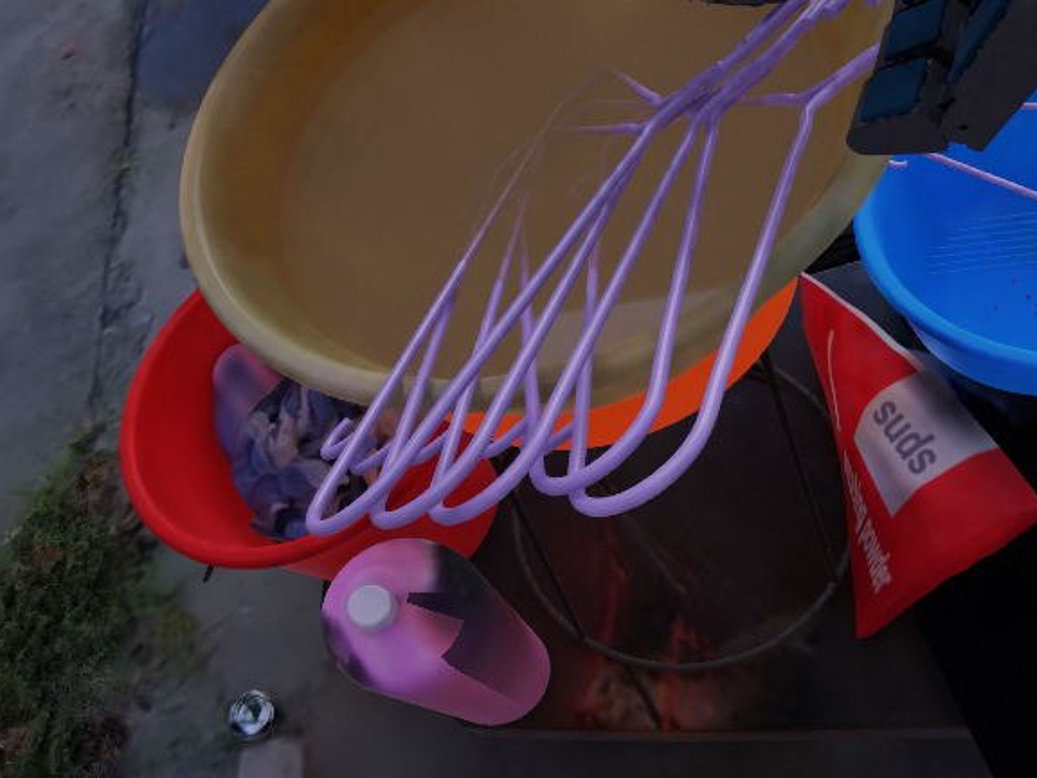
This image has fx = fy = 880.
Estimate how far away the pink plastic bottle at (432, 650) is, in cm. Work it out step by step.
Actual span ≈ 11.9 cm
Edges: (416, 703), (462, 555)
Apparent span = √((462 - 416)² + (703 - 555)²) = 155 px
Depth = focal length × actual span / apparent span = 880 × 11.9 / 155 = 67.6 cm
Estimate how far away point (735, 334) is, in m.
0.277
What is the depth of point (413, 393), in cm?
35.5
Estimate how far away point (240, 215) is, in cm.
50.2
